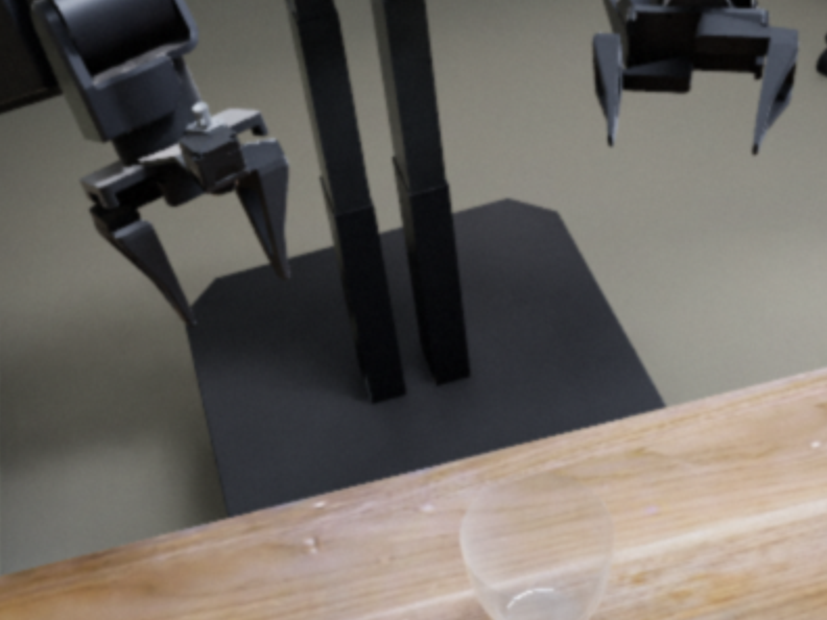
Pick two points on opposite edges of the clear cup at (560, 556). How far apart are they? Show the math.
Real size ≈ 9.0 cm
Edges: (478, 598), (613, 530)
Size in pixels = sqrt((613 - 478)^2 + (598 - 530)^2) = 151 px
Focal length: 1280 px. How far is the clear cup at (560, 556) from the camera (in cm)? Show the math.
Distance = focal length * real size / size in pixels = 1280 * 9.0 / 151 = 76.3 cm
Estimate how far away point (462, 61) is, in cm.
273.3
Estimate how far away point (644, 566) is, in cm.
84.7
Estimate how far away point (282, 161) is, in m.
0.73
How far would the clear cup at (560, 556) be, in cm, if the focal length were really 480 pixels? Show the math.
Distance = focal length * real size / size in pixels = 480 * 9.0 / 151 = 28.6 cm
